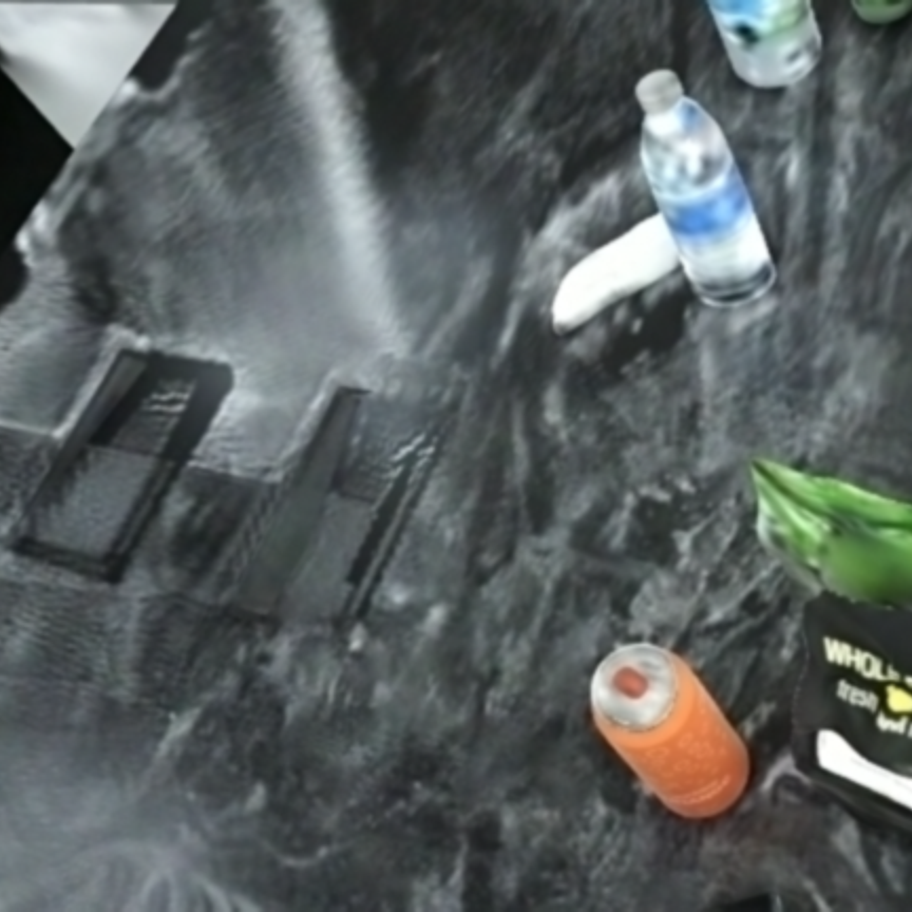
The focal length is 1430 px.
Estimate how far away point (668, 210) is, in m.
1.082
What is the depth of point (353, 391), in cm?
125.6
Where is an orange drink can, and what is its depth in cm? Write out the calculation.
Pixel: (642, 718)
Edges: (627, 763), (711, 696)
Size in pixels = √((711 - 627)² + (763 - 696)²) = 107 px
Physical size ≈ 6.5 cm
Depth = focal length × physical size / size in pixels = 1430 × 6.5 / 107 = 86.9 cm
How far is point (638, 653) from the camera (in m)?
0.854
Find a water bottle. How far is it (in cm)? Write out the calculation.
Pixel: (697, 191)
Edges: (663, 219), (744, 186)
Size in pixels = √((744 - 663)² + (219 - 186)²) = 87 px
Physical size ≈ 6.6 cm
Depth = focal length × physical size / size in pixels = 1430 × 6.6 / 87 = 108.5 cm
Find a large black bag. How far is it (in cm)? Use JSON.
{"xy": [868, 733], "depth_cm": 83.3}
